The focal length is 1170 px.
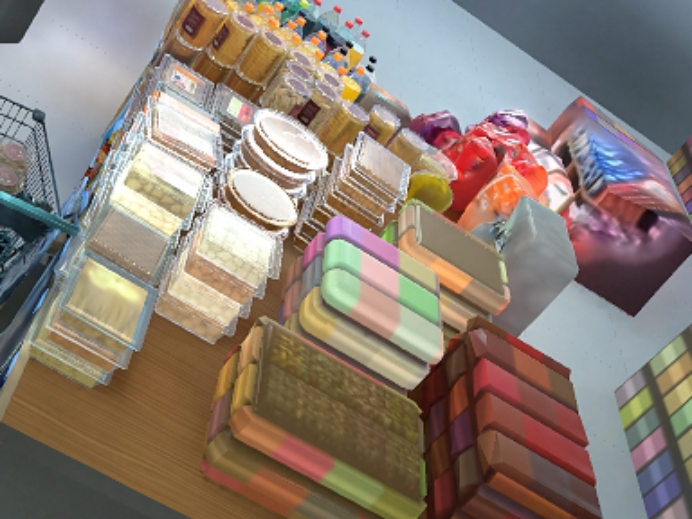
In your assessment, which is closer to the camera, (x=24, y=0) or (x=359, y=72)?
(x=24, y=0)

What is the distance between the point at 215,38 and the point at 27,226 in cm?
117.7

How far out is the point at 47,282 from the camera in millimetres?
3179

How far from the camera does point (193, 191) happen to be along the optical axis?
2.932m

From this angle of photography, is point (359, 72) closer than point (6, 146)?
No

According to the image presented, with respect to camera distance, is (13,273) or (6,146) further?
(13,273)

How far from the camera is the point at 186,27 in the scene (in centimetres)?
384.6

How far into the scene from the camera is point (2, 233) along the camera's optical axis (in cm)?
309.1

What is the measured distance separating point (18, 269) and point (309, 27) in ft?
5.181

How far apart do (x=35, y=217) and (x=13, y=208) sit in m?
0.056

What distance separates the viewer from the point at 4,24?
375.3 centimetres

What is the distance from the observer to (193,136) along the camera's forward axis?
10.238 feet

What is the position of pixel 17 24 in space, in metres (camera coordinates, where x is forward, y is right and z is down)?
(3.802, -1.070, -0.765)

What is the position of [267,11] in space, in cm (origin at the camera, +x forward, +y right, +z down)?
(406.9, -27.3, -86.3)

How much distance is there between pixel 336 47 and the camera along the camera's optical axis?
4487 mm

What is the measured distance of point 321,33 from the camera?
165.18 inches

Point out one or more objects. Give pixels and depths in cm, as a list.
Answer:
- clear snack box [175, 123]: 311.5 cm

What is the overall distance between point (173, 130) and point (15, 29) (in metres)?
1.056
